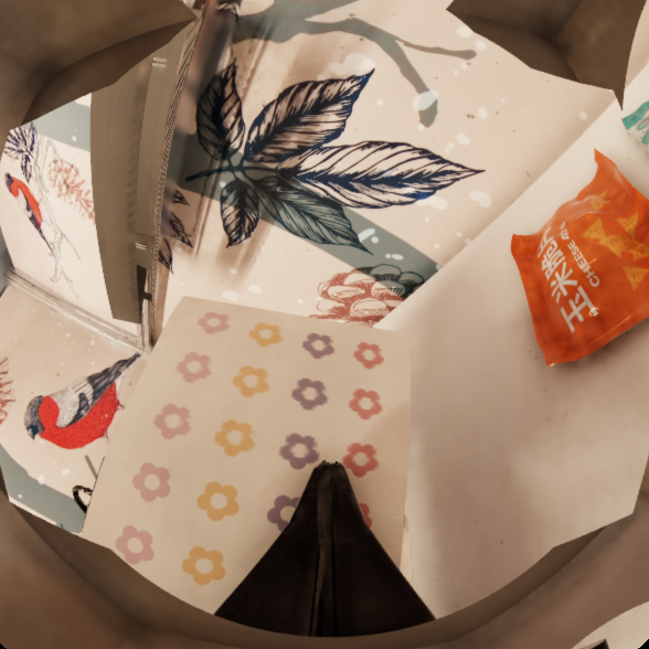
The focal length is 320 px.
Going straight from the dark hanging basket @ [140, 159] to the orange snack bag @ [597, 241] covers 44.2 cm.
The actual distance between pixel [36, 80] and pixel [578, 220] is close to 25.6 cm.
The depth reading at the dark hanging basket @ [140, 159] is 29.7 cm.
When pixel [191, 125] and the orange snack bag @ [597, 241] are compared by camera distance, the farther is pixel [191, 125].
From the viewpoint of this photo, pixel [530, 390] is 21.1 cm away.
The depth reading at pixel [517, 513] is 17.2 cm.
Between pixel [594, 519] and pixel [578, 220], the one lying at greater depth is pixel [578, 220].
